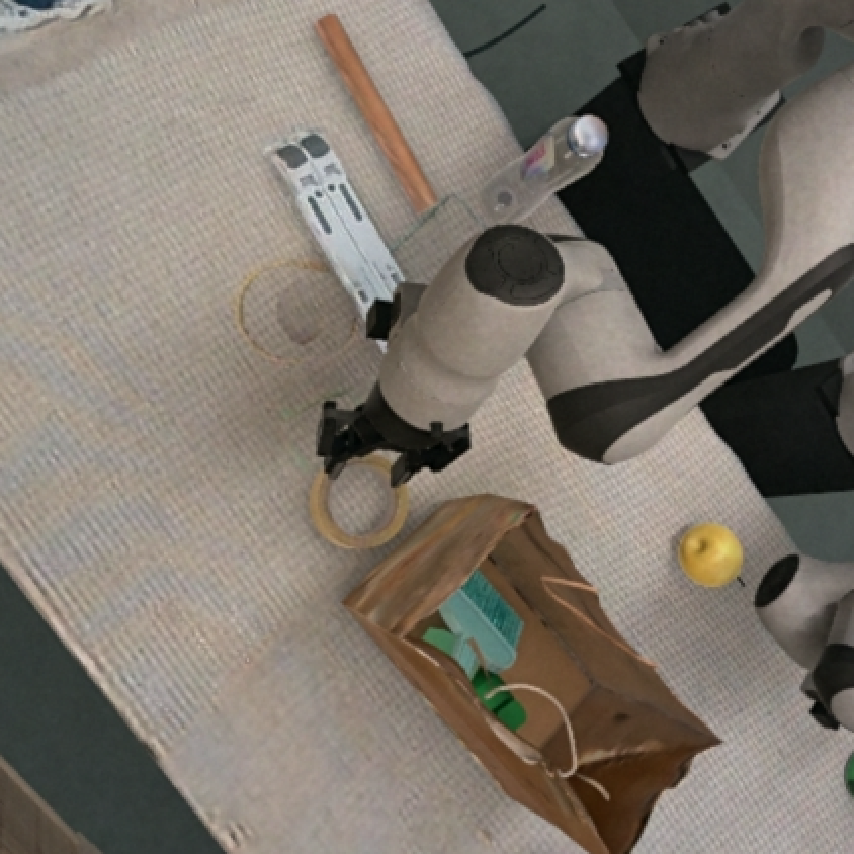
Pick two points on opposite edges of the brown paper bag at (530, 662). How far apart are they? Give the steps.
Physical size ≈ 34.9 cm
Endpoints: (416, 528), (654, 807)
Apparent size = √((654 − 416)² + (807 − 528)²) = 367 px
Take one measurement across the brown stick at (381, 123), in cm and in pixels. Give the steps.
Physical size ≈ 24.9 cm
Endpoints: (322, 16), (428, 208)
Apparent size = √((428 − 322)² + (208 − 16)²) = 219 px
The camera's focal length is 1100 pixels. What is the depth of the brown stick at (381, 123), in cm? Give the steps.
Depth = focal length × physical size / apparent size = 1100 × 24.9 / 219 = 125.1 cm
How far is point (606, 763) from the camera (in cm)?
111.0
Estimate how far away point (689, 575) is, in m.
1.301
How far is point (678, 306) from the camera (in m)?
2.082
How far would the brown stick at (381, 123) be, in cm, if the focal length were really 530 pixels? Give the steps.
Depth = focal length × physical size / apparent size = 530 × 24.9 / 219 = 60.3 cm
